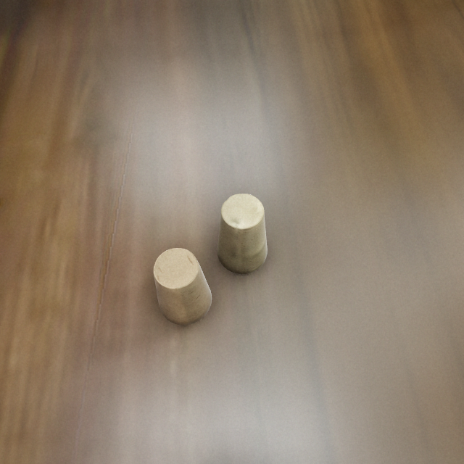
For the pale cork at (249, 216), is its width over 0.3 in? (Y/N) Y
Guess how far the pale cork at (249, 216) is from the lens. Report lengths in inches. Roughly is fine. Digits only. 6
